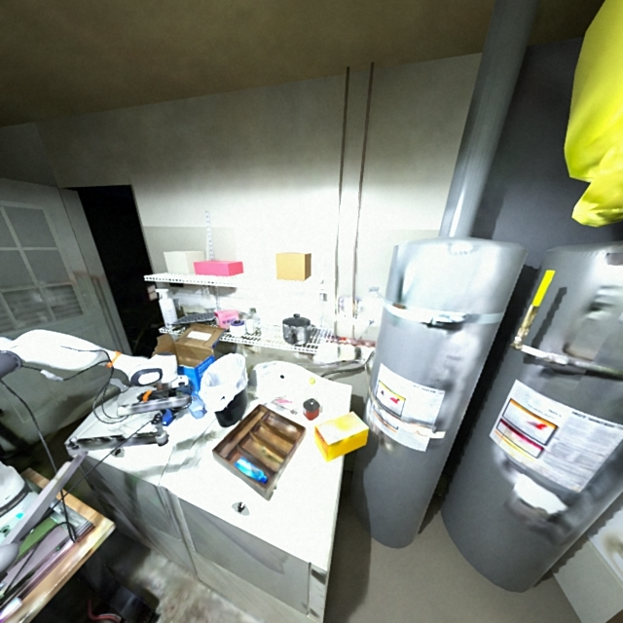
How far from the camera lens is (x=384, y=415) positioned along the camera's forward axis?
988mm

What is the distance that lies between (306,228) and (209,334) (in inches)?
37.01

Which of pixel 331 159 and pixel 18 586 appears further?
pixel 331 159

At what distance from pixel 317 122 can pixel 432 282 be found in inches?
41.37

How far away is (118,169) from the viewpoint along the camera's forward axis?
1.370 meters

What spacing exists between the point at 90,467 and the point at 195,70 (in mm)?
2074

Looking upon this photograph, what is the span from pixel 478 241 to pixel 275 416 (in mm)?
1155

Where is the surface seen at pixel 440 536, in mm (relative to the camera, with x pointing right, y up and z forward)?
(853, -1491, 1248)

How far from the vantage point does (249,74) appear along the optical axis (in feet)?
3.119

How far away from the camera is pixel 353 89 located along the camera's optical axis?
37.10 inches

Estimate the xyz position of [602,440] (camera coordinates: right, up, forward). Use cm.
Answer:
(106.3, -47.2, 69.0)

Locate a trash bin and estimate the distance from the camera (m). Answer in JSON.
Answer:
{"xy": [216, 383], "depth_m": 1.042}

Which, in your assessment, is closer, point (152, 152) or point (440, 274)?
point (440, 274)

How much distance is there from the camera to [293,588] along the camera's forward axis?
28.32 inches

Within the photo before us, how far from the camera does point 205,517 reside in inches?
29.73

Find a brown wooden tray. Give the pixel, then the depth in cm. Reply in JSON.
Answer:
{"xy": [260, 442], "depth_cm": 87.3}

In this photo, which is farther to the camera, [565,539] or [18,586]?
[565,539]

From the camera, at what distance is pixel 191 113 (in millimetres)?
1143

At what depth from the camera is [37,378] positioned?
157.0 cm

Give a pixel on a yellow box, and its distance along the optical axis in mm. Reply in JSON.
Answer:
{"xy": [333, 435], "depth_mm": 826}
